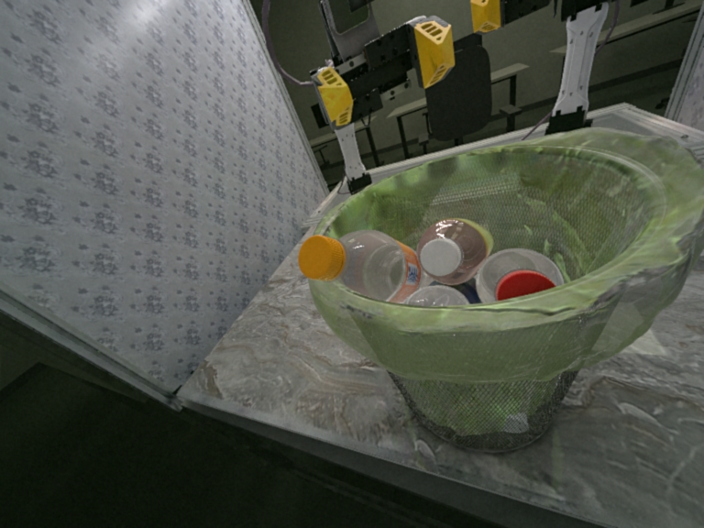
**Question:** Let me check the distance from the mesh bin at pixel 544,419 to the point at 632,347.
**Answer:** They're about 19.9 cm apart.

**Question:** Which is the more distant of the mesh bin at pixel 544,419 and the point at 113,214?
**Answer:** It's the point at 113,214.

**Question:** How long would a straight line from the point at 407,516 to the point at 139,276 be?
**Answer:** About 97.2 cm, straight-line.

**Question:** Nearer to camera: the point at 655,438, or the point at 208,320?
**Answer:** It's the point at 655,438.

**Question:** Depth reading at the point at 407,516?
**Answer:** About 69.5 cm from the camera.

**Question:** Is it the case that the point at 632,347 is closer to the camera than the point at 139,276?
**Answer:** Yes

